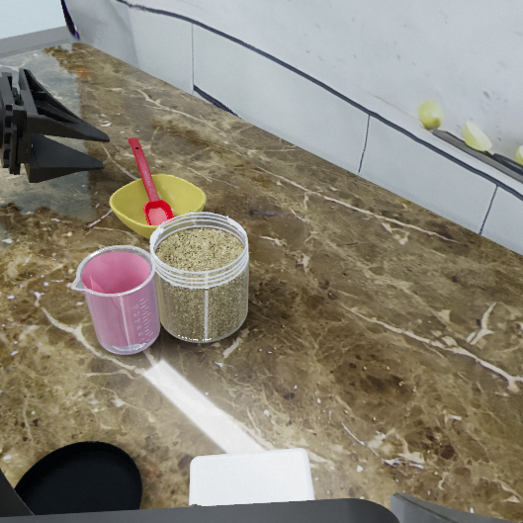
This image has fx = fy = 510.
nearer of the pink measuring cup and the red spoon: pink measuring cup
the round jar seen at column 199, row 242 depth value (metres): 0.47
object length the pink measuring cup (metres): 0.09
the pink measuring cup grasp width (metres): 0.06
